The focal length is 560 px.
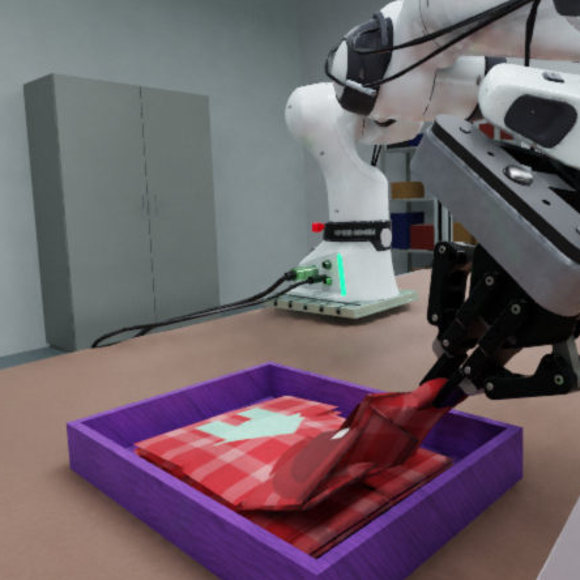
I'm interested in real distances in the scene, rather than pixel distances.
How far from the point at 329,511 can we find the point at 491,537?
0.332 ft

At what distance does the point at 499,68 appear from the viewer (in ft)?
0.959

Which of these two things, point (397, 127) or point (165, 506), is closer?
point (165, 506)

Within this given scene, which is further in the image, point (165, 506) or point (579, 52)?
point (579, 52)

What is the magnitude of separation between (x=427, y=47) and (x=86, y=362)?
59.9 cm

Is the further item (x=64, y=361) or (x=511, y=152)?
(x=64, y=361)

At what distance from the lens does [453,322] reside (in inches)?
14.75

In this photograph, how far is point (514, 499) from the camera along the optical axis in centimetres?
39.2

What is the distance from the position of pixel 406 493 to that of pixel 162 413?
23.7cm

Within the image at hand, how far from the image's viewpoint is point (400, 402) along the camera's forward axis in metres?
0.391

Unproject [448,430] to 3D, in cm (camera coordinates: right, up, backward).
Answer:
(12.8, -11.2, -45.2)

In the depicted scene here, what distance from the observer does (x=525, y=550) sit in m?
0.337

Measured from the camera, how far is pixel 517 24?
0.471m

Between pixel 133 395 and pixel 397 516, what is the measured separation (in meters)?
0.416

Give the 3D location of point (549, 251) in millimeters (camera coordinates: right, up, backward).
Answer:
(111, 17, -234)

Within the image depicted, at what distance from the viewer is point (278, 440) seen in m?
0.428

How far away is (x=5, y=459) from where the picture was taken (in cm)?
50.5
